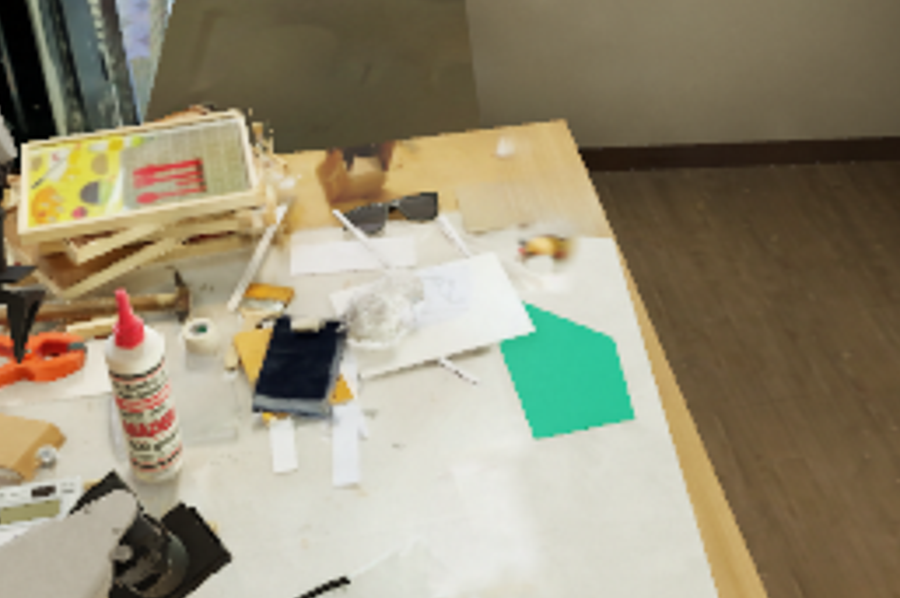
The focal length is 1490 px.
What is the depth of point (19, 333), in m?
1.59
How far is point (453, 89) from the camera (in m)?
2.50
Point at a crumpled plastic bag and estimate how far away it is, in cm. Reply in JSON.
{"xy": [386, 319], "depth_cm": 186.4}
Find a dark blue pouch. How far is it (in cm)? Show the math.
Pixel: (302, 379)
Edges: (263, 359), (339, 375)
Size in the image = sqrt((339 - 263)^2 + (375 - 359)^2) = 78 px
True size: about 9.7 cm
Depth = focal length * true size / size in the image = 1490 * 9.7 / 78 = 185.3 cm
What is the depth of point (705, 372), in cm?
312.5
